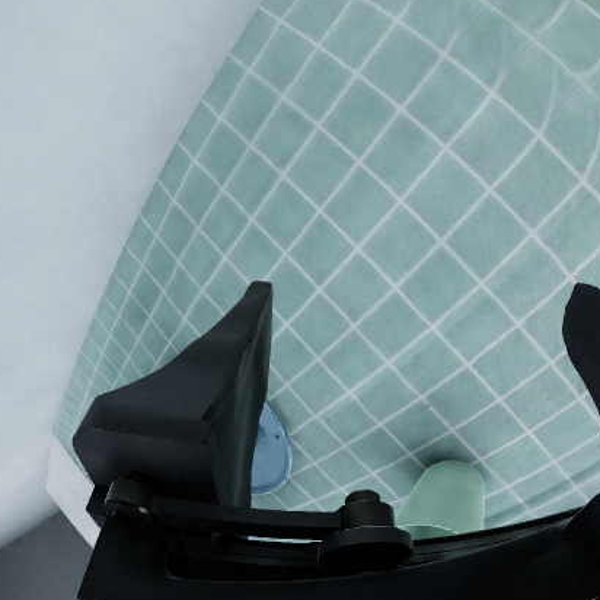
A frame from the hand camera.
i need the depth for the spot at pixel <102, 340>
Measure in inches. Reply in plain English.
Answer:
Roughly 19.6 inches from the viewpoint.
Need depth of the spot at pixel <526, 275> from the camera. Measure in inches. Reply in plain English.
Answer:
I'd say 9.0 inches.
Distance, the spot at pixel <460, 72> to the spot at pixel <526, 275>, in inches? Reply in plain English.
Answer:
That's roughly 5.4 inches.
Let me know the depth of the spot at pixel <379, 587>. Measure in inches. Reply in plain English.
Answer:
Looks like 1.5 inches.
